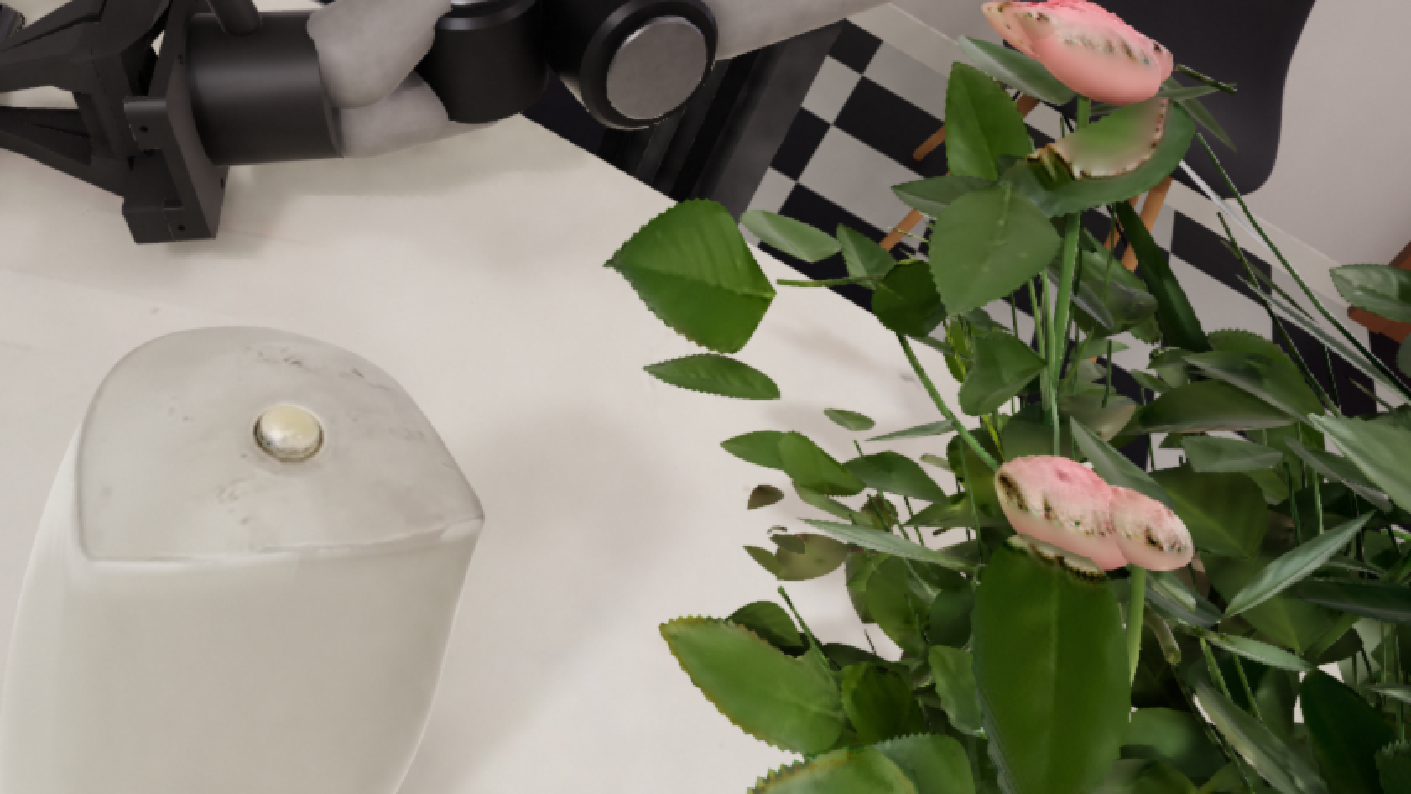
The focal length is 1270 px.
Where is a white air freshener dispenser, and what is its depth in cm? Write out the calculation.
Location: (240, 717)
Edge pixels: (15, 616), (424, 730)
Size in the image = √((424 - 15)² + (730 - 616)²) = 425 px
Physical size ≈ 8.0 cm
Depth = focal length · physical size / size in the image = 1270 · 8.0 / 425 = 23.9 cm
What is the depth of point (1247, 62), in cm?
192.1
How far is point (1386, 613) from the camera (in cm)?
19.5
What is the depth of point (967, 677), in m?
0.18
